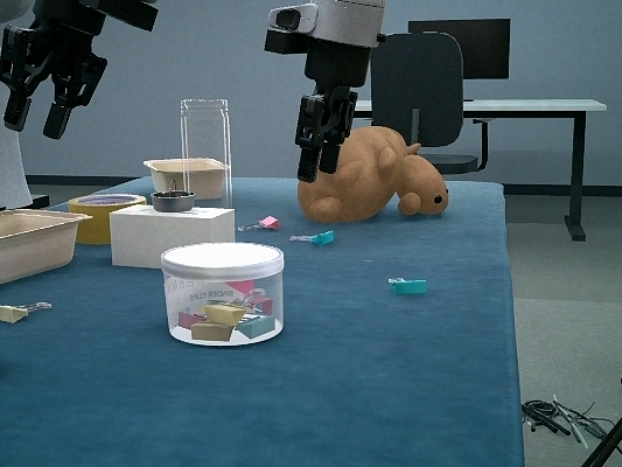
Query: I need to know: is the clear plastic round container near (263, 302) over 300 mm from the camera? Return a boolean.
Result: true
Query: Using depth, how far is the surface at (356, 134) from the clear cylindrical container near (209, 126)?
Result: roughly 220 mm
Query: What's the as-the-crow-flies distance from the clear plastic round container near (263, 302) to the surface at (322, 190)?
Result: roughly 533 mm
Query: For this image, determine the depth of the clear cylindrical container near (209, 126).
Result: roughly 1156 mm
